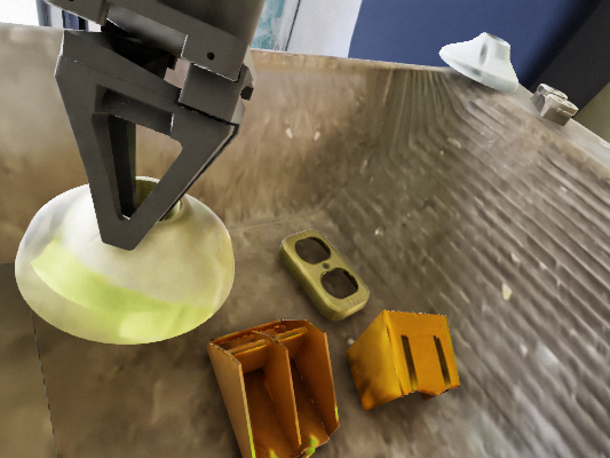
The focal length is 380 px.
Query: Tell me the distance from the viewpoint to the surface at <16, 329>. Answer in cm.
Result: 23.6
Query: closer to camera: the orange compartmented plastic box located at <255, 404> or the cream double socket cover plate located at <309, 279>?
Result: orange compartmented plastic box
Query: how far away is the orange compartmented plastic box located at <255, 404> from the white lamp holder located at <176, 300>
Answer in cm.
Result: 9.2
Query: Report the depth value at the surface at <411, 181>. Answer in cm.
Result: 40.0
